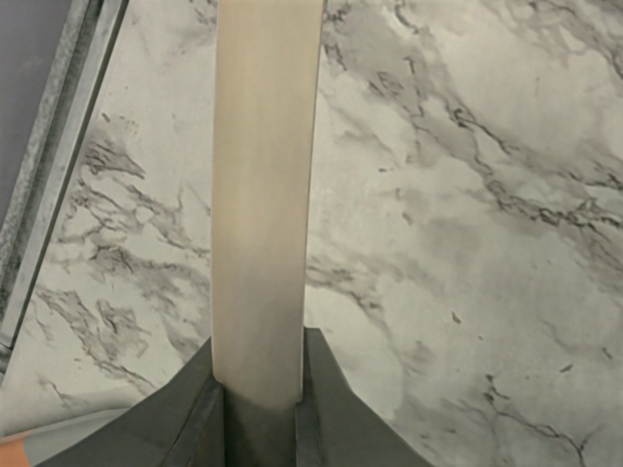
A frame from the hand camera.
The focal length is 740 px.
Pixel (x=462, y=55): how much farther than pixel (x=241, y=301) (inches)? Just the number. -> 9.2
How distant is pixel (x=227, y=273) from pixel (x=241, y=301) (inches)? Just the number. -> 0.2
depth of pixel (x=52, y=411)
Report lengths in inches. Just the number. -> 17.5
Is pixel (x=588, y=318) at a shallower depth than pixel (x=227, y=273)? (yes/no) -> No
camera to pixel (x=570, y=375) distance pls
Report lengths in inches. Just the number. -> 13.7
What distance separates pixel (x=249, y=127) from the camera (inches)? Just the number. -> 3.7
